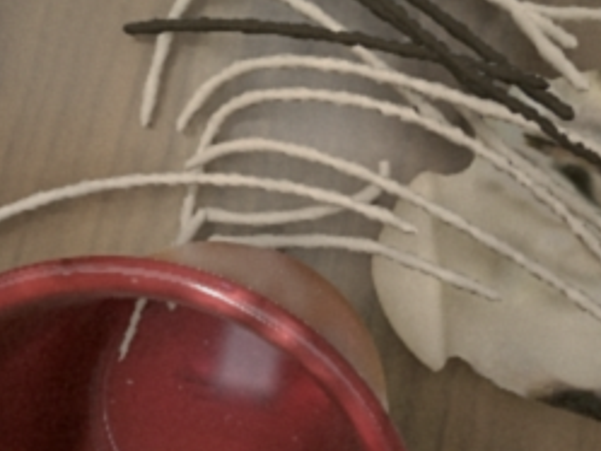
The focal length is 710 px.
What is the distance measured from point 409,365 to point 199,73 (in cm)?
8.9

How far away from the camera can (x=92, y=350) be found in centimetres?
17.9

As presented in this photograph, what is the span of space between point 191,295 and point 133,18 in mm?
103

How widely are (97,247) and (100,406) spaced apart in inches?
1.55

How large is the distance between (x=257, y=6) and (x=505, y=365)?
106mm

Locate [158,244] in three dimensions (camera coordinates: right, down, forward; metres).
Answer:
(-0.035, 0.005, 0.181)

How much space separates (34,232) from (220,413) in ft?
0.212

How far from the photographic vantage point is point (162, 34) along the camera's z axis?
17.1 cm

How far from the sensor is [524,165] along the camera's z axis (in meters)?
0.151

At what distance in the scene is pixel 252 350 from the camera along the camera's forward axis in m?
0.176

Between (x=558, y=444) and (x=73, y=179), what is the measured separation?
138mm

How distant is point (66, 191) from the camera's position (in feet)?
0.567

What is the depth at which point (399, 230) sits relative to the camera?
16.5cm

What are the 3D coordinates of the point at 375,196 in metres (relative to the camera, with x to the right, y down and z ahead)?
(0.018, -0.007, 0.167)

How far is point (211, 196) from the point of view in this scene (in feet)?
0.586

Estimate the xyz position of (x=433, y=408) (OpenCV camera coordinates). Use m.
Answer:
(0.033, 0.046, 0.177)

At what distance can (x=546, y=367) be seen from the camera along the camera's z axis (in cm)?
16.8

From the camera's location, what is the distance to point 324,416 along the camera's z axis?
176mm
